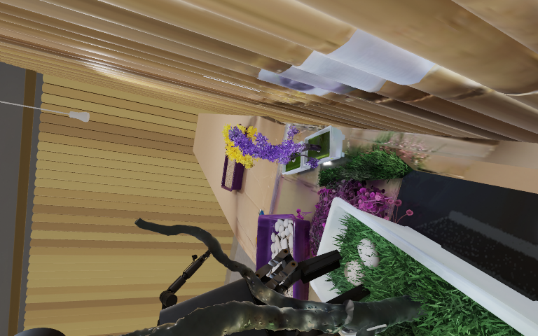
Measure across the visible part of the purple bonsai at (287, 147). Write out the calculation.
True size ≈ 21.2 cm
Edge pixels: (236, 147), (342, 147)
Size in pixels = 342 − 236 = 106 px
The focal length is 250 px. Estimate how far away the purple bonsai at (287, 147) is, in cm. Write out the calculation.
Distance = focal length × true size / size in pixels = 250 × 21.2 / 106 = 50.0 cm
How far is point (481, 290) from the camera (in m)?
0.18
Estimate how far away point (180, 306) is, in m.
0.26
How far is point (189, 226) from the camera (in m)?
0.23
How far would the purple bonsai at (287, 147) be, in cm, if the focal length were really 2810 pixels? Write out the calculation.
Distance = focal length × true size / size in pixels = 2810 × 21.2 / 106 = 562.0 cm
